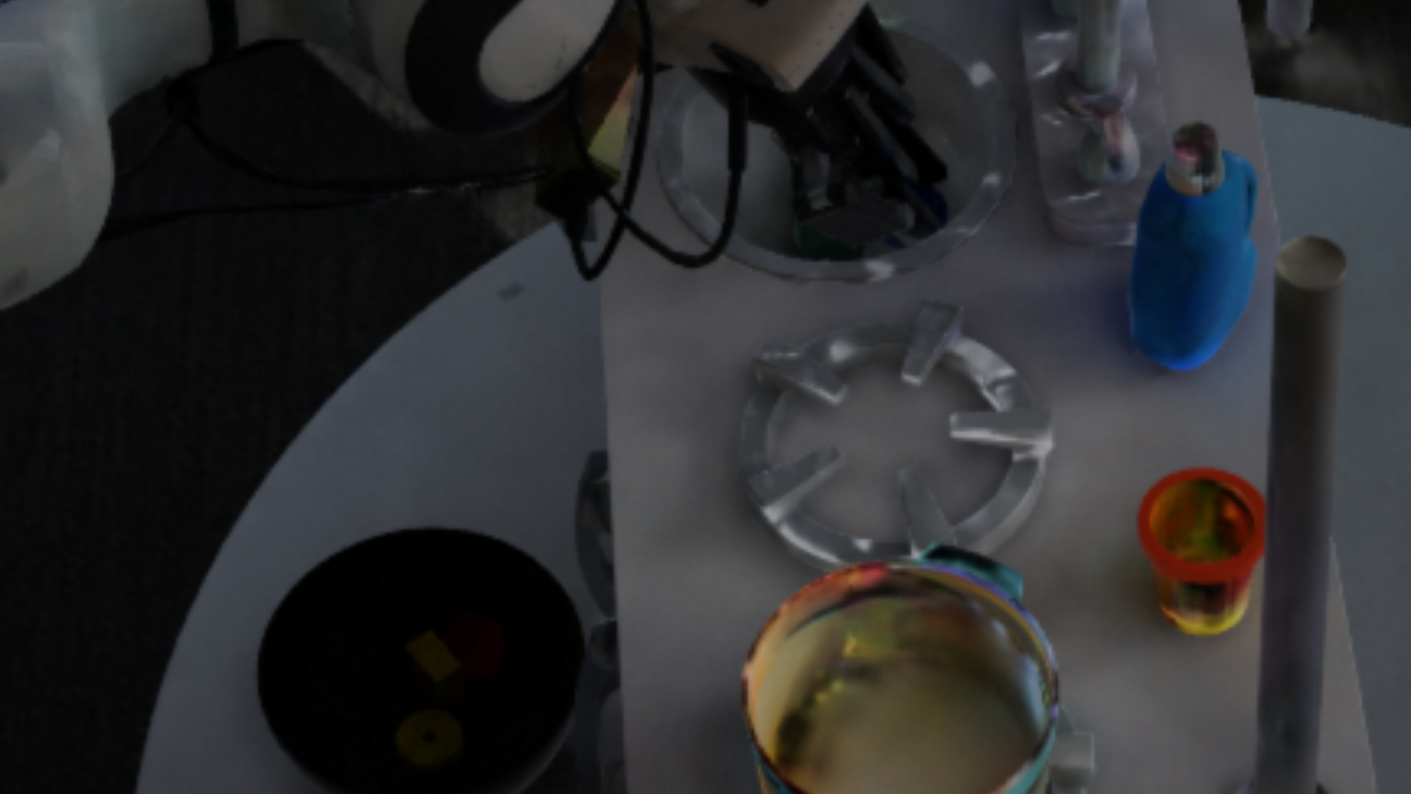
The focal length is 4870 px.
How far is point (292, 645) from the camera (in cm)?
257.3
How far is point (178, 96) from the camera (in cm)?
205.8
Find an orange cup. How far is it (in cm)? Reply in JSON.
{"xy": [1193, 508], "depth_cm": 203.7}
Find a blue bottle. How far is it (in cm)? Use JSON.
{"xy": [1200, 302], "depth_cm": 208.6}
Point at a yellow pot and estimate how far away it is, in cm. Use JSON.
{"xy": [945, 704], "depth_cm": 199.0}
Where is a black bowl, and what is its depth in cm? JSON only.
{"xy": [331, 710], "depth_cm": 258.3}
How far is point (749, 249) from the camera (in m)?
2.192
